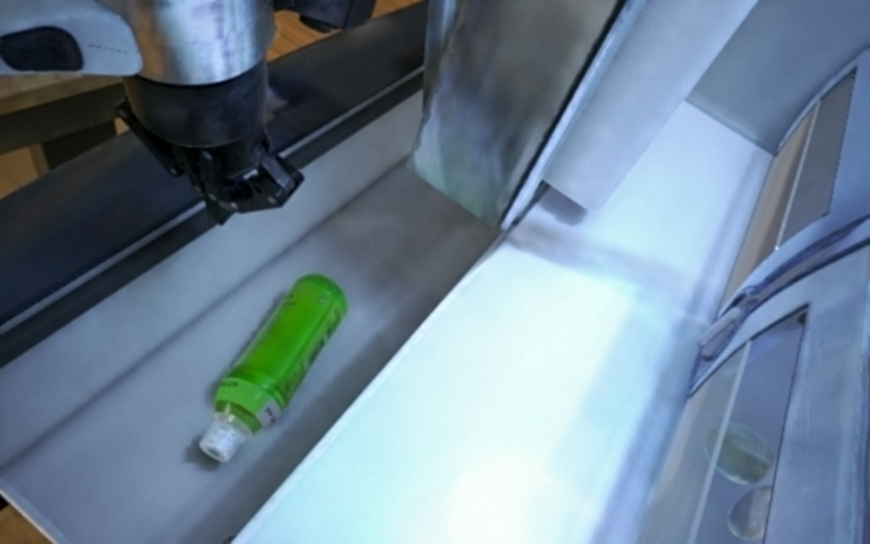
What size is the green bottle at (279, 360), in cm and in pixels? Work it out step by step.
Real span ≈ 17.4 cm
Opposite edges: (230, 426), (336, 284)
Apparent span = √((336 - 230)² + (426 - 284)²) = 177 px
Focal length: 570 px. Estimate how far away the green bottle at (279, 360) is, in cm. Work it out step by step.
Depth = focal length · real span / apparent span = 570 · 17.4 / 177 = 56.0 cm
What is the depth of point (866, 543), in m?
0.204
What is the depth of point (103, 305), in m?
0.460
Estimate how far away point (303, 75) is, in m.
0.624
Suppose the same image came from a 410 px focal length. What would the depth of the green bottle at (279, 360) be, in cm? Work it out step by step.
Depth = focal length · real span / apparent span = 410 · 17.4 / 177 = 40.3 cm
